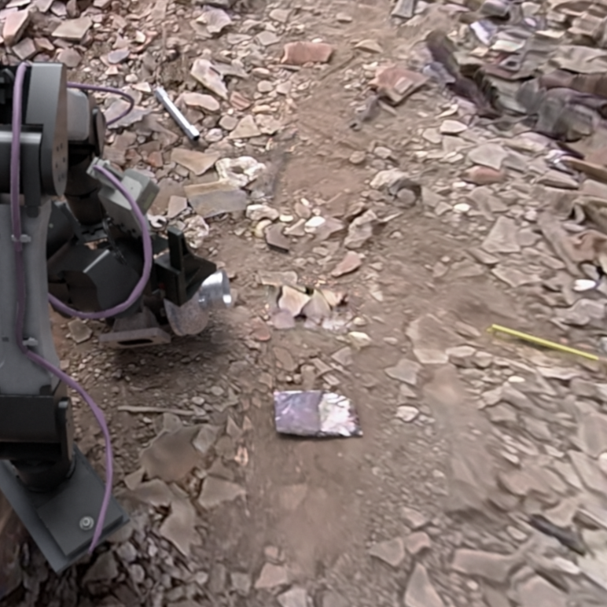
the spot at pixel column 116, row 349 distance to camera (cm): 106.1
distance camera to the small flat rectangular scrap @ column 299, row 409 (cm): 103.1
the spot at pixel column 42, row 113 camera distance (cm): 66.0
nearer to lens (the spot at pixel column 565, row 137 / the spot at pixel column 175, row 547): spot at pixel column 175, row 547
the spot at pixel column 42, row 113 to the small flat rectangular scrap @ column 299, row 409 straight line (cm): 53.8
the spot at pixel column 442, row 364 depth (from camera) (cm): 110.4
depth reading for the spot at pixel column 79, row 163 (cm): 93.5
